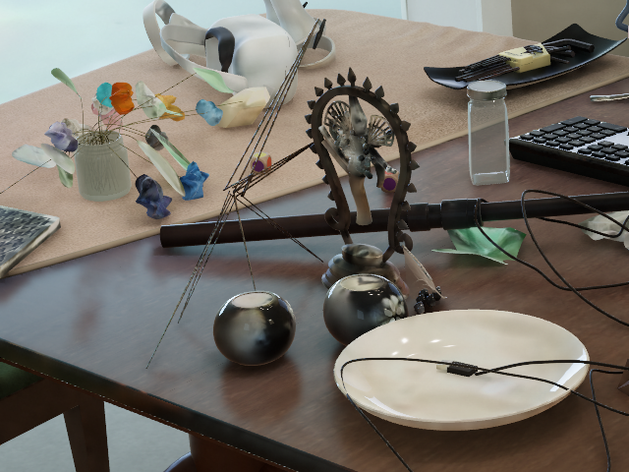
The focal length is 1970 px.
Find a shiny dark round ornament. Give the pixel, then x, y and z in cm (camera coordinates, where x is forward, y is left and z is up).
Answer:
(264,316), at (179.3, 4.5, -7.3)

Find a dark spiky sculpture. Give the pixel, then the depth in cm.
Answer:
(363,255), 193.5 cm

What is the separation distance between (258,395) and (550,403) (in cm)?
27.6

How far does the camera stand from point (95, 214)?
219.4 centimetres

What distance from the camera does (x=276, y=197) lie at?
2.210 metres

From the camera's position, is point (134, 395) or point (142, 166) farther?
point (142, 166)

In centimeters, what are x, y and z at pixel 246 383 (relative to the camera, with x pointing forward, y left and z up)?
(178.6, 6.2, -13.4)

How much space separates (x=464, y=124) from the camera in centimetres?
236.9

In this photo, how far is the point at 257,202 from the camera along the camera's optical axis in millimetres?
2197

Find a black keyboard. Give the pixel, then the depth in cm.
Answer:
[596,150], 220.1 cm

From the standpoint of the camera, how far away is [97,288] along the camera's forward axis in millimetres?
2018

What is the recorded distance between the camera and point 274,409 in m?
1.735

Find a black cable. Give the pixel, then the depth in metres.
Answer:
(592, 287), 1.894 metres

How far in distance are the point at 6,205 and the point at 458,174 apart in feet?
1.688

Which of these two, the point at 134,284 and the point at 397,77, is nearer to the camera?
the point at 134,284

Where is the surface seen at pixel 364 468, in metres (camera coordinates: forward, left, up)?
(1.623, -0.041, -0.191)

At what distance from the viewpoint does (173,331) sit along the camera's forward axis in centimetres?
190.4

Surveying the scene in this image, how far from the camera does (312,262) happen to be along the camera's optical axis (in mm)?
2035

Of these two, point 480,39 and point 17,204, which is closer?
point 17,204

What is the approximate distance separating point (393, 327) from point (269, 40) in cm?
74.1

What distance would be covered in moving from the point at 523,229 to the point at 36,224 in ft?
1.725
